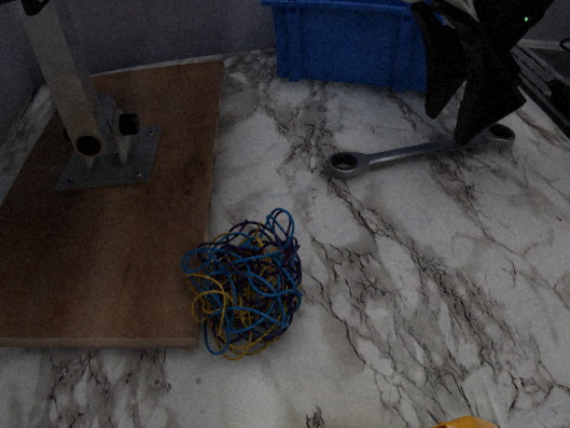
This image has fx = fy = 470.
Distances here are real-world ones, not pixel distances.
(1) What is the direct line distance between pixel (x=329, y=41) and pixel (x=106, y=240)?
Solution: About 36 cm.
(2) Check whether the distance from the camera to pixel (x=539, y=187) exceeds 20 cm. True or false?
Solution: True.
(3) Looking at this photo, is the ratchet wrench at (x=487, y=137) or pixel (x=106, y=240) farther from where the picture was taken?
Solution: The ratchet wrench at (x=487, y=137).
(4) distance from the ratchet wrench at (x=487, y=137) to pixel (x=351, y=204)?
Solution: About 19 cm.
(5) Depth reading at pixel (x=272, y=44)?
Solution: About 71 cm.
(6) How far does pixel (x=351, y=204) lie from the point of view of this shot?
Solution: About 42 cm.
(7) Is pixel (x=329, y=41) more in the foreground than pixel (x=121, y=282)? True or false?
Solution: False.
